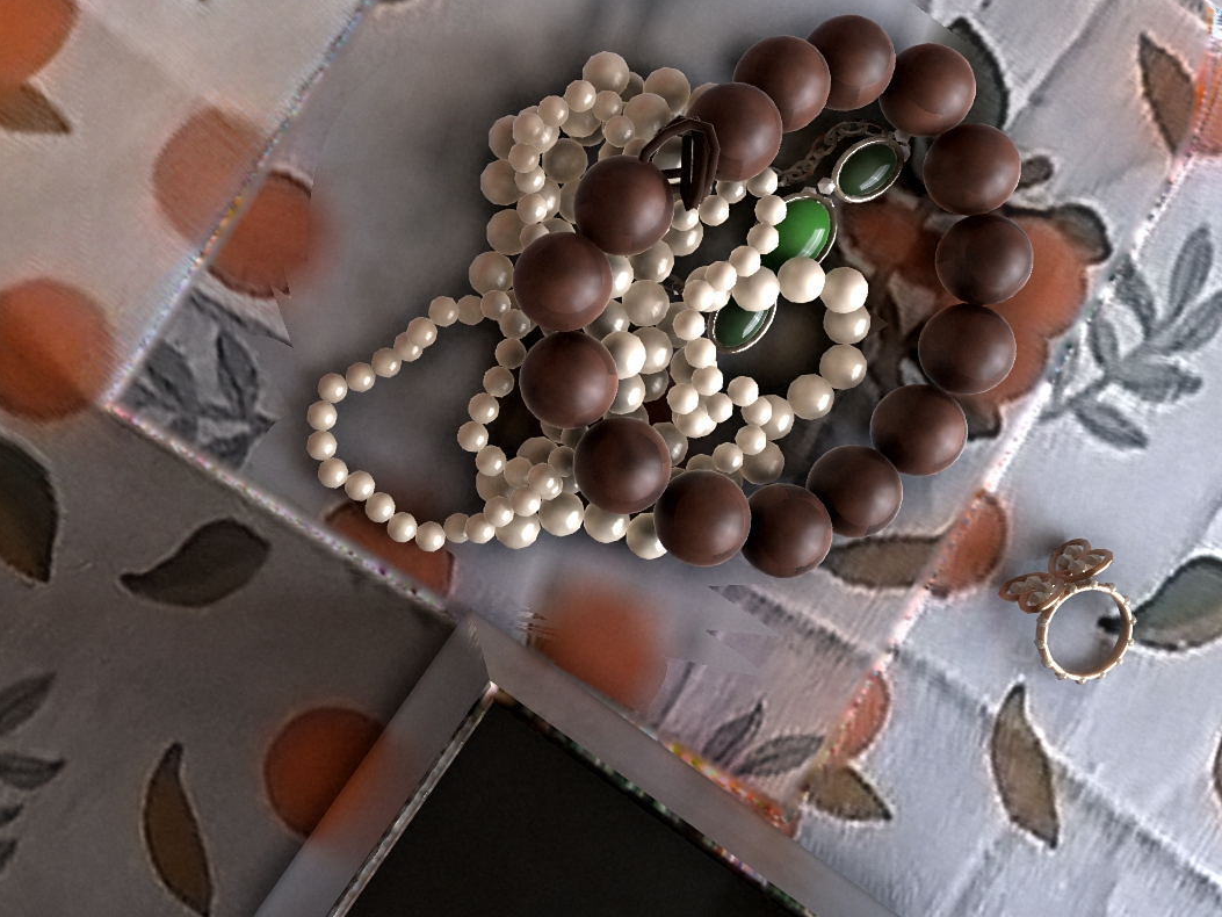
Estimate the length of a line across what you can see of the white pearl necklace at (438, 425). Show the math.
Real size ≈ 3.3 cm
Edges: (394, 344), (495, 529)
Apparent size = √((495 - 394)² + (529 - 344)²) = 211 px
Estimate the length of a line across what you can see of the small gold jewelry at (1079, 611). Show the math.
Real size ≈ 2.0 cm
Edges: (1048, 562), (1114, 666)
Apparent size = √((1114 - 1048)² + (666 - 562)²) = 123 px
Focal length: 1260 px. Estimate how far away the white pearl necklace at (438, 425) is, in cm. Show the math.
Depth = focal length × real size / apparent size = 1260 × 3.3 / 211 = 19.7 cm
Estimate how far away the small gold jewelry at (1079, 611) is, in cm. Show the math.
Depth = focal length × real size / apparent size = 1260 × 2.0 / 123 = 20.5 cm
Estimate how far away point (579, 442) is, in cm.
18.6
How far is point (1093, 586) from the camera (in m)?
0.20
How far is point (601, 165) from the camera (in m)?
0.18
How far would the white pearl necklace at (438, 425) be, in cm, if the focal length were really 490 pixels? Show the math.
Depth = focal length × real size / apparent size = 490 × 3.3 / 211 = 7.7 cm
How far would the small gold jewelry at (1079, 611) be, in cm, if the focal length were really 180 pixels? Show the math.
Depth = focal length × real size / apparent size = 180 × 2.0 / 123 = 2.9 cm
